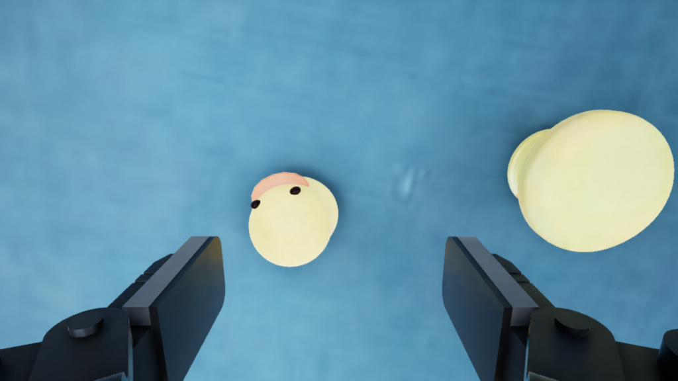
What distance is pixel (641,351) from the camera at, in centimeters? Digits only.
6.4
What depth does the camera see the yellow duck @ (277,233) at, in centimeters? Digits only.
12.5
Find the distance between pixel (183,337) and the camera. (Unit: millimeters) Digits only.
82
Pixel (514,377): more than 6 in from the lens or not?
No.
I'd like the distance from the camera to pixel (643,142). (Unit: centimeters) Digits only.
12.0
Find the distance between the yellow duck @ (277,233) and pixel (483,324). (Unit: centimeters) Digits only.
7.0
